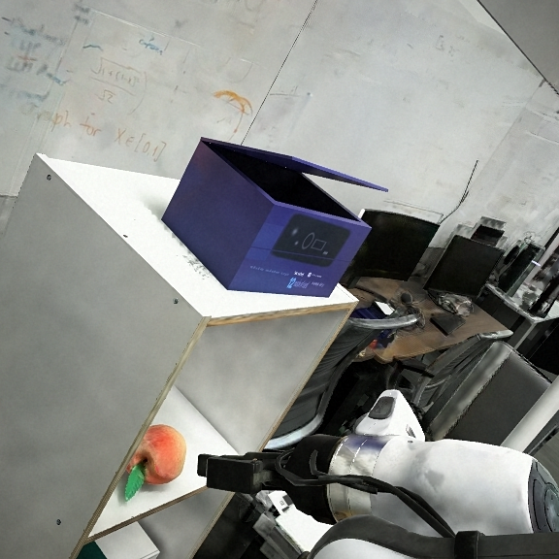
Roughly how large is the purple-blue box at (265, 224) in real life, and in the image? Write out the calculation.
Real size ≈ 22.2 cm
Opposite edges: (173, 193), (355, 255)
Size in pixels = √((355 - 173)² + (255 - 193)²) = 192 px
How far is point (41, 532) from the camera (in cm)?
69.2
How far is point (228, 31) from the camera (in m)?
1.84
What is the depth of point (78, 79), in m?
1.59
